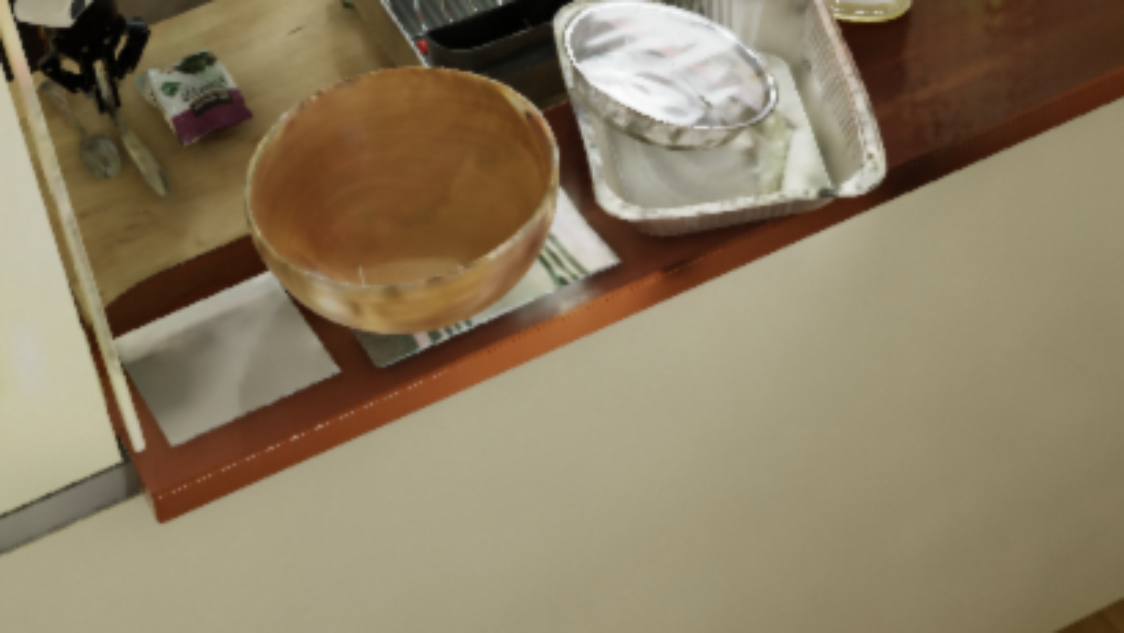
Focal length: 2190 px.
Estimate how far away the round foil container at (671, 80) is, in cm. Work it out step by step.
Real size ≈ 20.3 cm
Edges: (564, 26), (757, 123)
Size in the image = √((757 - 564)² + (123 - 26)²) = 216 px
Depth = focal length · real size / size in the image = 2190 · 20.3 / 216 = 205.8 cm
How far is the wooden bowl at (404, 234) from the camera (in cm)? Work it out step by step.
Real size ≈ 28.2 cm
Edges: (244, 200), (556, 200)
Size in the image = 556 - 244 = 312 px
Depth = focal length · real size / size in the image = 2190 · 28.2 / 312 = 197.9 cm
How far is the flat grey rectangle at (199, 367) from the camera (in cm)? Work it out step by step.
Real size ≈ 16.5 cm
Edges: (141, 394), (304, 320)
Size in the image = √((304 - 141)² + (394 - 320)²) = 179 px
Depth = focal length · real size / size in the image = 2190 · 16.5 / 179 = 201.9 cm
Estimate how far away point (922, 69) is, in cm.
211.6
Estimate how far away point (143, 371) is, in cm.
199.6
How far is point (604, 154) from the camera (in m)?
2.037
